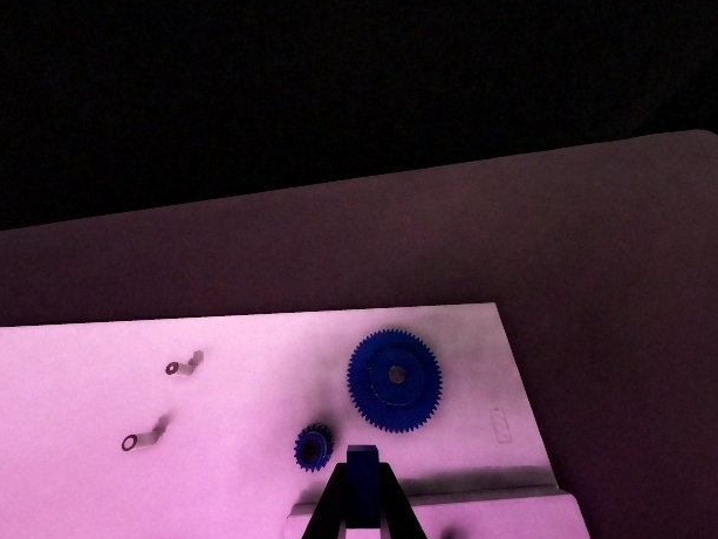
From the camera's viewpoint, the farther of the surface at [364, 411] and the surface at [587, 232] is the surface at [587, 232].
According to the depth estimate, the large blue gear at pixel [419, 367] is 6.0 in from the camera.
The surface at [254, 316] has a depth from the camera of 7.3 in.
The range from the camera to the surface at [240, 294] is 7.9 in.
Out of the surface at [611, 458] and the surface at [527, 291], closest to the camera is the surface at [611, 458].
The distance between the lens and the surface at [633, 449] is 6.1 in.
